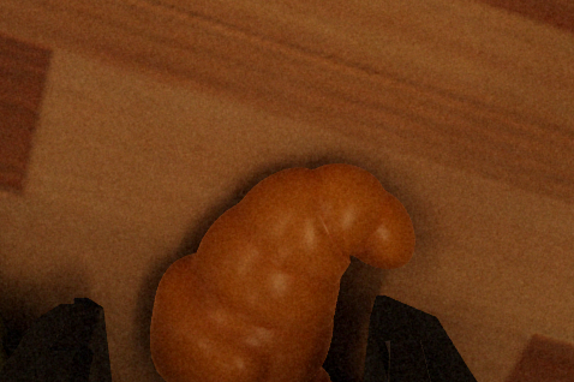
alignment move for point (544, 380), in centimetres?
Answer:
Just 6.6 centimetres to the right and 1.8 centimetres down.
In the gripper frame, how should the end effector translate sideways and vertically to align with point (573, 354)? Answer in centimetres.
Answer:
The in-plane displacement from the gripper axis to point (573, 354) amounts to 7.1 centimetres to the right and 1.1 centimetres down.
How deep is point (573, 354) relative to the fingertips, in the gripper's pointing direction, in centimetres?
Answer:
I'd say 1.4 centimetres.
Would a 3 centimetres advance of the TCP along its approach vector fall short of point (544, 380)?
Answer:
Nope.
